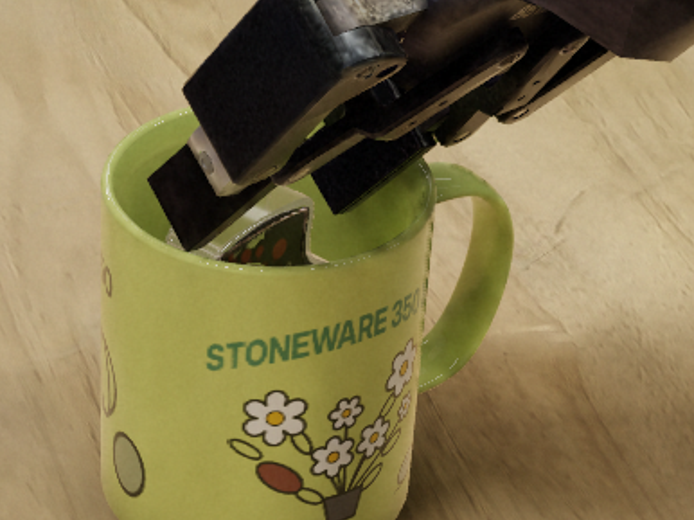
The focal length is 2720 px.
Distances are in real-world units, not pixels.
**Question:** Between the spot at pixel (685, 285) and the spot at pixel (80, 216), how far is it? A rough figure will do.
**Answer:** roughly 19 cm

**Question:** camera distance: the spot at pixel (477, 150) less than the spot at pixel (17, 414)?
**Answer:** no

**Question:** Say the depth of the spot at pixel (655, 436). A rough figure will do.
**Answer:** I'd estimate 77 cm.

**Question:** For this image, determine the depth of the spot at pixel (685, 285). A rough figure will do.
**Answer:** The camera is 84 cm from the spot at pixel (685, 285).

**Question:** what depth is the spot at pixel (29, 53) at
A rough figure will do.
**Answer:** The depth is 94 cm.

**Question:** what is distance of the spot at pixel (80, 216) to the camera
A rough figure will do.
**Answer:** The depth is 85 cm.

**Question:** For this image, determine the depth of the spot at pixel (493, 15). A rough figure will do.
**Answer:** Around 60 cm.

